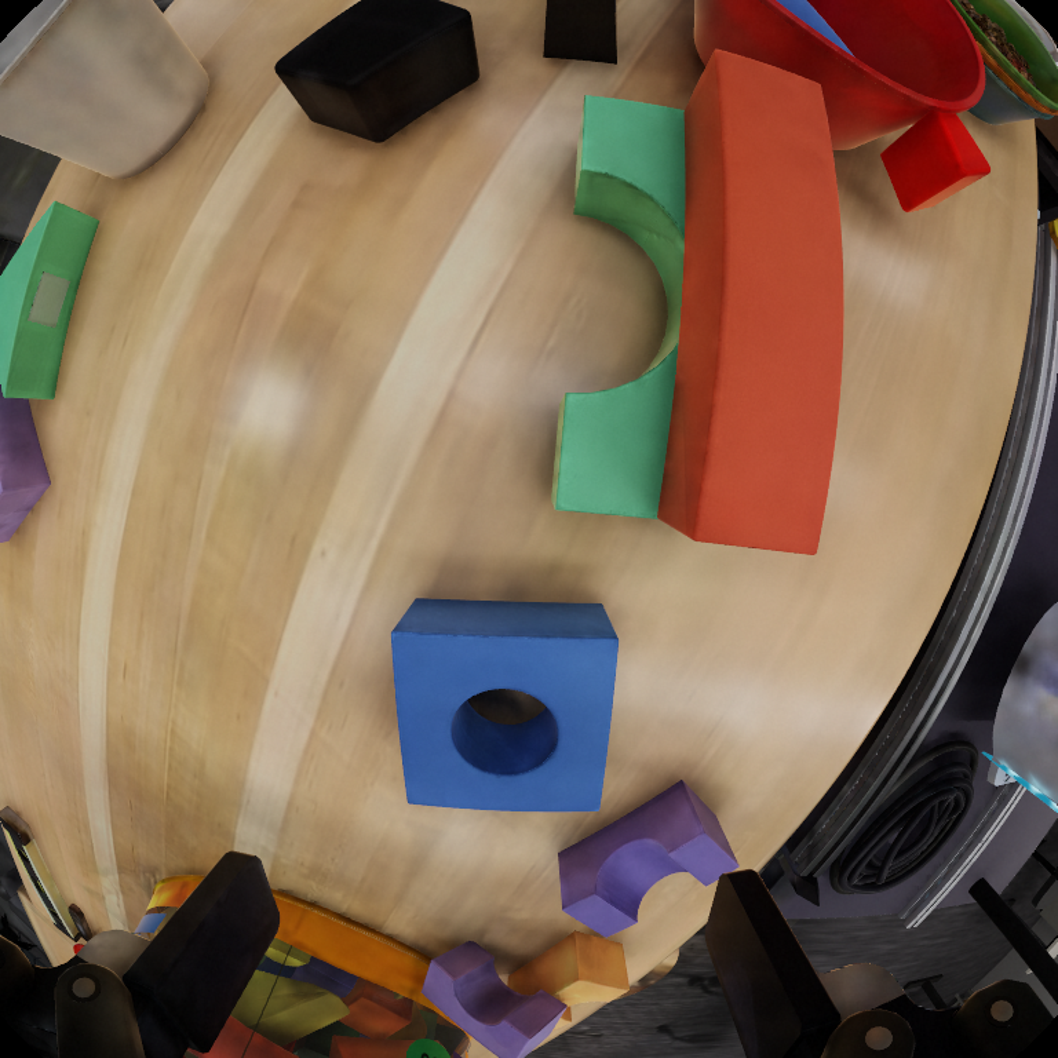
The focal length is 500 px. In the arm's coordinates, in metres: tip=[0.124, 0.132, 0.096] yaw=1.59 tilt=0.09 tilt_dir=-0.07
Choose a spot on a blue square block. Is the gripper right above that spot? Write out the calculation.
Blue square block: at (442, 655)
Going straight down, the gripper lands at: (510, 653)
Gap right in the image ≈ -0.021 m
Gap up in the image ≈ 0.016 m
Image right, in the arm's axes = (cos(yaw), sin(yaw)) = (cos(1.59), sin(1.59)) = (-0.019, 1.000)
Image up, in the arm's axes = (-sin(yaw), cos(yaw)) = (-1.000, -0.019)
Move = gap right * image right + gap up * image up = -0.021 * (-0.019, 1.000) + 0.016 * (-1.000, -0.019) = (-0.016, -0.021) m
Goal = tip + move = (0.124, 0.132) + (-0.016, -0.021) = (0.108, 0.111) m
Distance to move = sqrt((-0.016)^2 + (-0.021)^2) = 0.026 m
Lined up (within 0.02 m)? 0.026 >= 0.02, so no
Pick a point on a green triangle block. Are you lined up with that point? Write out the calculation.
Green triangle block: at (33, 302)
Going straight down, the gripper lands at: (510, 653)
Gap right in the image ≈ -0.243 m
Gap up in the image ≈ 0.174 m
Image right, in the arm's axes = (cos(yaw), sin(yaw)) = (cos(1.59), sin(1.59)) = (-0.019, 1.000)
Image up, in the arm's axes = (-sin(yaw), cos(yaw)) = (-1.000, -0.019)
Move = gap right * image right + gap up * image up = -0.243 * (-0.019, 1.000) + 0.174 * (-1.000, -0.019) = (-0.169, -0.246) m
Goal = tip + move = (0.124, 0.132) + (-0.169, -0.246) = (-0.045, -0.114) m
Distance to move = sqrt((-0.169)^2 + (-0.246)^2) = 0.298 m
Lined up (within 0.02 m)? 0.298 >= 0.02, so no
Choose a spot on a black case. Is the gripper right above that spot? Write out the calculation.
Black case: at (389, 55)
Going straight down, the gripper lands at: (510, 653)
Gap right in the image ≈ -0.042 m
Gap up in the image ≈ 0.232 m
Image right, in the arm's axes = (cos(yaw), sin(yaw)) = (cos(1.59), sin(1.59)) = (-0.019, 1.000)
Image up, in the arm's axes = (-sin(yaw), cos(yaw)) = (-1.000, -0.019)
Move = gap right * image right + gap up * image up = -0.042 * (-0.019, 1.000) + 0.232 * (-1.000, -0.019) = (-0.231, -0.046) m
Goal = tip + move = (0.124, 0.132) + (-0.231, -0.046) = (-0.107, 0.086) m
Distance to move = sqrt((-0.231)^2 + (-0.046)^2) = 0.236 m
Lined up (within 0.02 m)? 0.236 >= 0.02, so no
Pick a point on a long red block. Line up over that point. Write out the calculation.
Long red block: at (766, 391)
Going straight down, the gripper lands at: (510, 653)
Gap right in the image ≈ 0.066 m
Gap up in the image ≈ 0.098 m
Image right, in the arm's axes = (cos(yaw), sin(yaw)) = (cos(1.59), sin(1.59)) = (-0.019, 1.000)
Image up, in the arm's axes = (-sin(yaw), cos(yaw)) = (-1.000, -0.019)
Move = gap right * image right + gap up * image up = 0.066 * (-0.019, 1.000) + 0.098 * (-1.000, -0.019) = (-0.099, 0.064) m
Goal = tip + move = (0.124, 0.132) + (-0.099, 0.064) = (0.025, 0.196) m
Distance to move = sqrt((-0.099)^2 + 0.064^2) = 0.118 m
Already lined up (within 0.02 m)? 0.118 >= 0.02, so no
